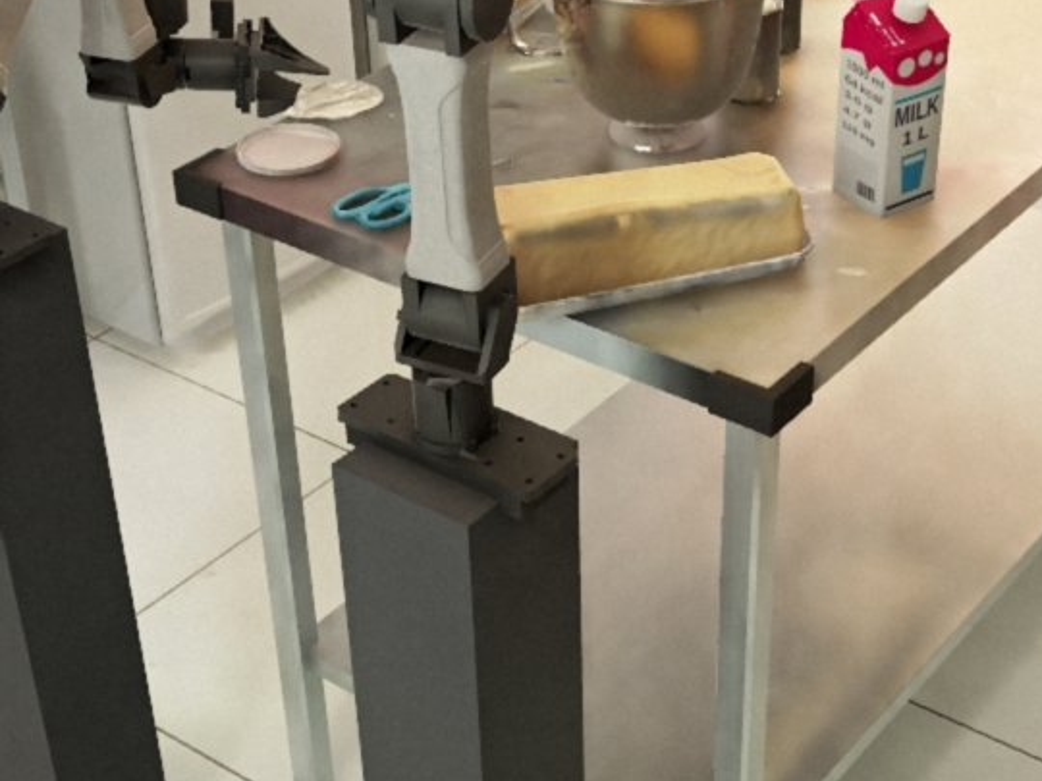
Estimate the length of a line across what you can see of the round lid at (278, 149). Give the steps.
True size: about 10.6 cm
Endpoints: (237, 149), (341, 149)
Apparent size = 341 - 237 = 104 px
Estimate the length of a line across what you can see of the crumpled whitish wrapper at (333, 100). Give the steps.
True size: about 9.1 cm
Endpoints: (295, 100), (381, 100)
Apparent size = 381 - 295 = 86 px
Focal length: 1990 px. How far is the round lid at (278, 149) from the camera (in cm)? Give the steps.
Depth = focal length * true size / apparent size = 1990 * 10.6 / 104 = 202.8 cm
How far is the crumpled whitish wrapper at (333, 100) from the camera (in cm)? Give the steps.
Depth = focal length * true size / apparent size = 1990 * 9.1 / 86 = 210.6 cm
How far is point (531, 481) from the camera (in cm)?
152.0
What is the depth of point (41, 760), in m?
2.143
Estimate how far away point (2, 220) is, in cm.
186.6
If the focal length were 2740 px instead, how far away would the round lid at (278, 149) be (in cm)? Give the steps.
Depth = focal length * true size / apparent size = 2740 * 10.6 / 104 = 279.3 cm
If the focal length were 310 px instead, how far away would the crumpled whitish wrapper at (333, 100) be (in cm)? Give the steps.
Depth = focal length * true size / apparent size = 310 * 9.1 / 86 = 32.8 cm
